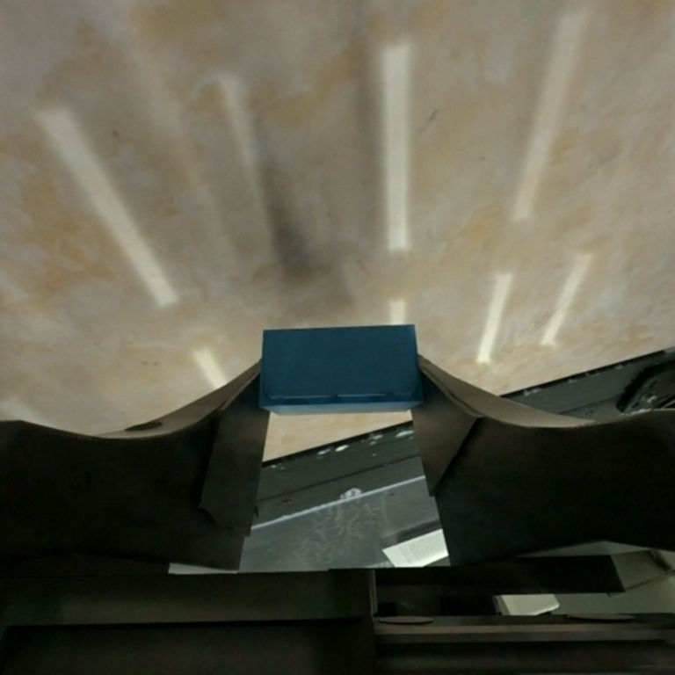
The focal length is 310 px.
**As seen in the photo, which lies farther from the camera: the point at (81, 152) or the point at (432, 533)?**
the point at (432, 533)

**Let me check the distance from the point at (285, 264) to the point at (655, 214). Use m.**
0.228 m

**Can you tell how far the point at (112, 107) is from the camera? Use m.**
0.106 m

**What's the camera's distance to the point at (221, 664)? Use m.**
0.024 m

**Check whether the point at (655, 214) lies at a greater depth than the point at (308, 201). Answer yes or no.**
yes

